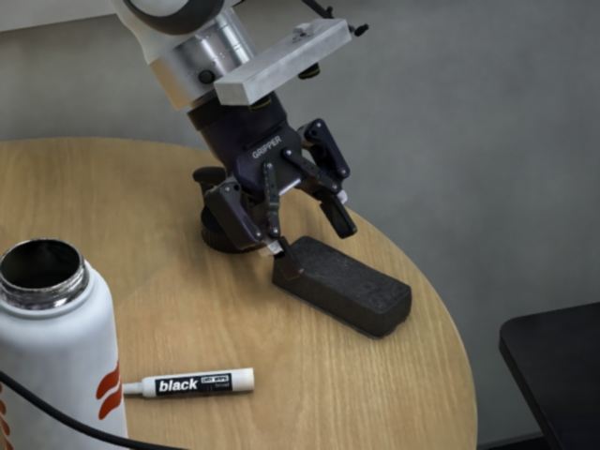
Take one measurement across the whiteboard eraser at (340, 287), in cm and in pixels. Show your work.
Actual span ≈ 5.7 cm
Edge pixels: (327, 314), (355, 259)
Span in pixels = sqrt((355 - 327)^2 + (314 - 259)^2) = 62 px
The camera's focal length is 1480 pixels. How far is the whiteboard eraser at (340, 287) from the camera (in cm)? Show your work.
Distance = focal length * actual span / span in pixels = 1480 * 5.7 / 62 = 136.1 cm
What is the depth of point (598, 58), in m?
1.734
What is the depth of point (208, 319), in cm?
131.1
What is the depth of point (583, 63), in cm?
173.2
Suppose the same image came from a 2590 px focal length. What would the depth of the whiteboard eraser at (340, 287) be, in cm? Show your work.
Distance = focal length * actual span / span in pixels = 2590 * 5.7 / 62 = 238.1 cm
